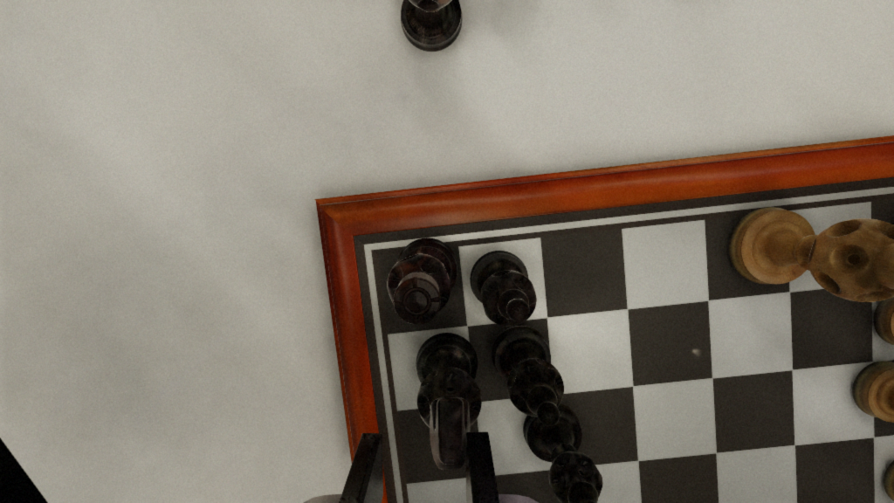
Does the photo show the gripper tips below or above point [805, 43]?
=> below
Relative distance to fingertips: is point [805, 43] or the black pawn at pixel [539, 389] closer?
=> the black pawn at pixel [539, 389]
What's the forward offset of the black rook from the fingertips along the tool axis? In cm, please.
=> roughly 3.2cm
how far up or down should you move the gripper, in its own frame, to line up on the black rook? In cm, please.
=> 5.8cm up
